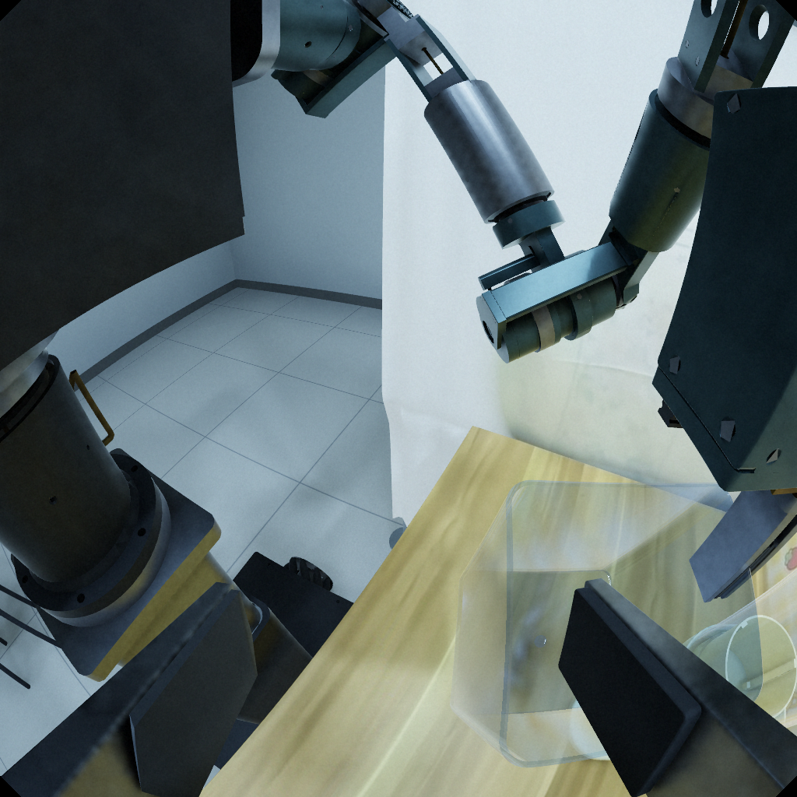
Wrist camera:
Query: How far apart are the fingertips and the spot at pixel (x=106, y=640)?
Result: 216 millimeters
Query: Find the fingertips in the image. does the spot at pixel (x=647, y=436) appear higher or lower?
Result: higher
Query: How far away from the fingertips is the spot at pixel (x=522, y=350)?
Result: 246 millimeters
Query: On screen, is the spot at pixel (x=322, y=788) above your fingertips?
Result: no
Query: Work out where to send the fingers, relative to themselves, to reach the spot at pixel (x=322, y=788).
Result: left: 77 millimeters / down: 337 millimeters / forward: 149 millimeters
